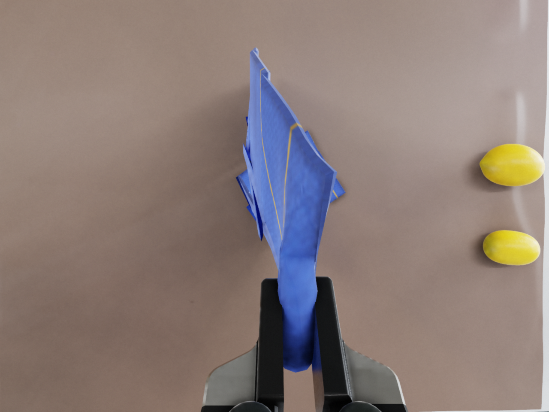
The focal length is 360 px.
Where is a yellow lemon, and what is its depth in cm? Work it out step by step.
Pixel: (520, 249)
Endpoints: (510, 264), (513, 230)
Apparent size = sqrt((513 - 510)^2 + (264 - 230)^2) = 34 px
Actual size ≈ 5.4 cm
Distance = focal length * actual size / apparent size = 360 * 5.4 / 34 = 57.2 cm
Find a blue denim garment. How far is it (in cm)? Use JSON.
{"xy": [294, 170], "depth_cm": 11.3}
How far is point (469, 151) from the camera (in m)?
0.614
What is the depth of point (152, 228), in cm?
60.1
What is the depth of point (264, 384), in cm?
8.6
